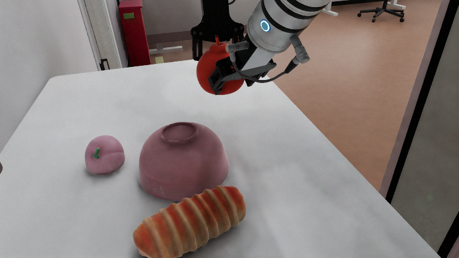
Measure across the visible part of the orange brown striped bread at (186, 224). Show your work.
Real size ≈ 14.0 cm
Opposite edges: (138, 249), (243, 197)
Size in the image = √((243 - 138)² + (249 - 197)²) = 117 px
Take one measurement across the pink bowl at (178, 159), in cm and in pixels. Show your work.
Real size ≈ 13.6 cm
Opposite edges: (138, 174), (223, 146)
Size in the image = √((223 - 138)² + (174 - 146)²) = 89 px
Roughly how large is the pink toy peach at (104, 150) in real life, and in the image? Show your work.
Real size ≈ 6.5 cm
Opposite edges: (104, 134), (104, 174)
Size in the image = 174 - 134 = 40 px
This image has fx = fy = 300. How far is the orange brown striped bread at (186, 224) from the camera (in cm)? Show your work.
Distance = focal length × real size / size in the image = 300 × 14.0 / 117 = 35.9 cm
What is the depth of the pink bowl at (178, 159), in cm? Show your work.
Distance = focal length × real size / size in the image = 300 × 13.6 / 89 = 45.8 cm
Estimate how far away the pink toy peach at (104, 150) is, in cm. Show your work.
Distance = focal length × real size / size in the image = 300 × 6.5 / 40 = 48.8 cm
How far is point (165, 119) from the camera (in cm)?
64.5
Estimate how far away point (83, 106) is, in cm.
71.1
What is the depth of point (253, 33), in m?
0.335
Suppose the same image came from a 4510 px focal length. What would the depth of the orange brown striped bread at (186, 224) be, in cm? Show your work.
Distance = focal length × real size / size in the image = 4510 × 14.0 / 117 = 539.7 cm
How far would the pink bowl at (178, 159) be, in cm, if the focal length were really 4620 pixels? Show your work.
Distance = focal length × real size / size in the image = 4620 × 13.6 / 89 = 706.0 cm
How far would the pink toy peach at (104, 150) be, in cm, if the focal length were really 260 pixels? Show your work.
Distance = focal length × real size / size in the image = 260 × 6.5 / 40 = 42.2 cm
